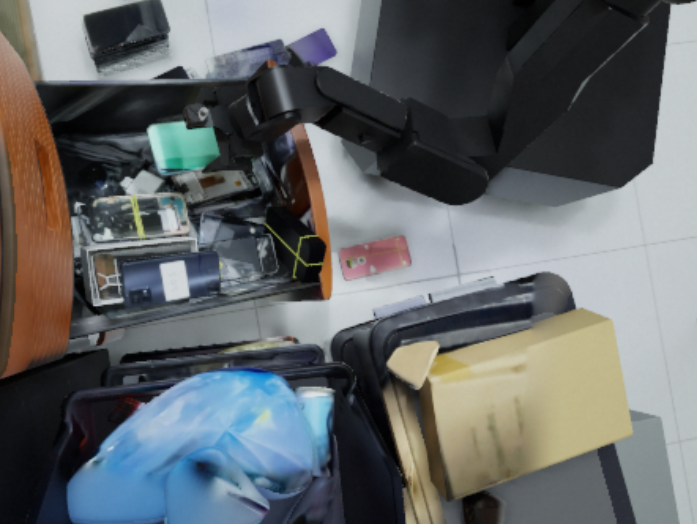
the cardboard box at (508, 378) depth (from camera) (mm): 684
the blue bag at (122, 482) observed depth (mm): 561
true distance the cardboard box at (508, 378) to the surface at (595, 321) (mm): 144
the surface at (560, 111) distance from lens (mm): 771
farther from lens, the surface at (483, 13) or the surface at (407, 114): surface at (483, 13)
